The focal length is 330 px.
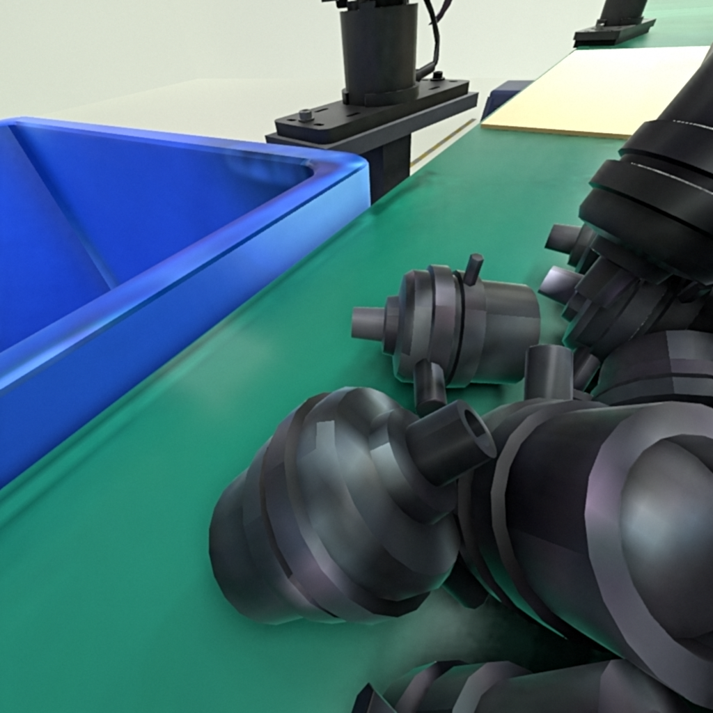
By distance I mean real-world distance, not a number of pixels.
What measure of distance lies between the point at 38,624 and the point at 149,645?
0.025 meters

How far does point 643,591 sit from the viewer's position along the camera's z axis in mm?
35

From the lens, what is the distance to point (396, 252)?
0.153 metres

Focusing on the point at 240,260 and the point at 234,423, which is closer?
the point at 234,423

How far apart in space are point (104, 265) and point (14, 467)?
482 millimetres

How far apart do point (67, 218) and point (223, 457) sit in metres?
0.514

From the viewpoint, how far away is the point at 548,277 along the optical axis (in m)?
0.096

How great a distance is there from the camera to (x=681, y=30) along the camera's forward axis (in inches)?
23.56

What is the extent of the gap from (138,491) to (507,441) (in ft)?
0.289

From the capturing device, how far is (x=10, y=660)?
0.063 meters

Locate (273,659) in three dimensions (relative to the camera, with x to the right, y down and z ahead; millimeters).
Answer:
(-15, 55, 60)

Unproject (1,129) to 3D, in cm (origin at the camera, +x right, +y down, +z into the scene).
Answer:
(-38.5, -24.7, 36.0)

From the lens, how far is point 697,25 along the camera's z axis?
635 millimetres

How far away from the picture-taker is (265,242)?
0.136m

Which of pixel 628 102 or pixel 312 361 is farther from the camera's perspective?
pixel 628 102

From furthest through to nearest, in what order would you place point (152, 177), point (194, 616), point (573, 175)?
point (152, 177) > point (573, 175) > point (194, 616)

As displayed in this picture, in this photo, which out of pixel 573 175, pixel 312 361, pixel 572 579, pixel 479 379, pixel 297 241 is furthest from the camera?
pixel 573 175

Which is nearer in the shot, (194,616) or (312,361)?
(194,616)

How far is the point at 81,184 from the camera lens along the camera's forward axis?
1.168ft

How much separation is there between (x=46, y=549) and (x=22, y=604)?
10mm

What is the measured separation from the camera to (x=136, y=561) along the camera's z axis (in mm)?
73

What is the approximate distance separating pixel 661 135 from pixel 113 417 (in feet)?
0.480

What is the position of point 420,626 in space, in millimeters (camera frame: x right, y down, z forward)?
(12, 50, 62)
